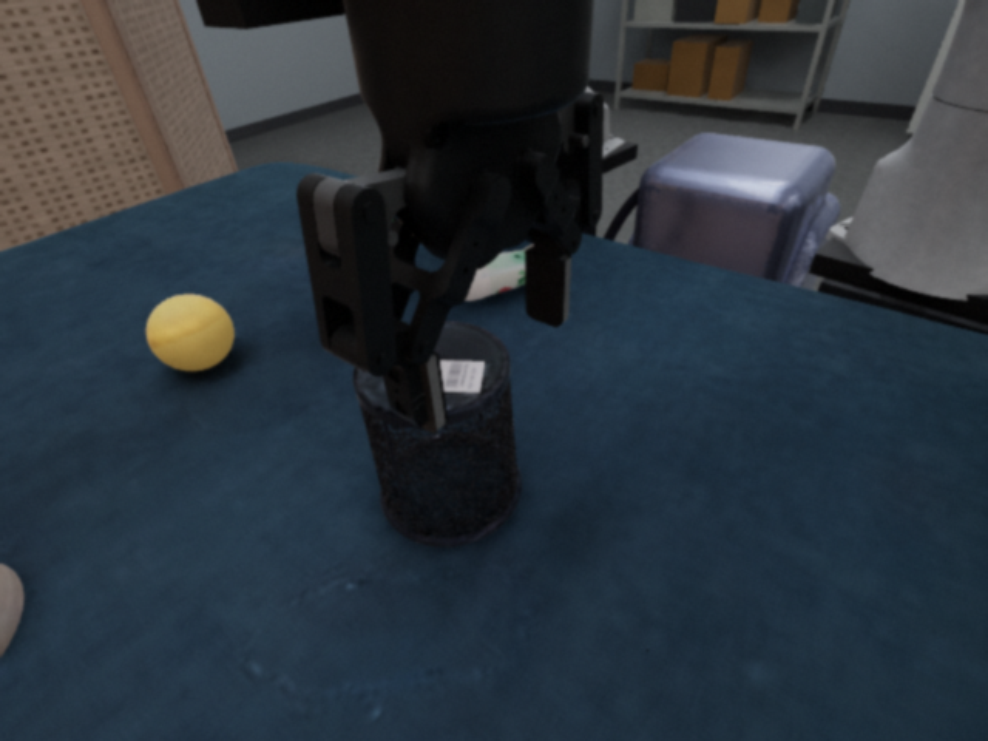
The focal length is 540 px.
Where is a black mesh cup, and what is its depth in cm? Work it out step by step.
Location: (459, 346)
Edge pixels: (372, 451), (512, 419)
Span in the image = sqrt((512 - 372)^2 + (451 - 419)^2) = 144 px
True span ≈ 7.7 cm
Distance = focal length * true span / span in the image = 540 * 7.7 / 144 = 28.9 cm
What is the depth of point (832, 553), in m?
0.292
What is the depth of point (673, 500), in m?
0.325
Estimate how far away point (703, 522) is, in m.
0.312
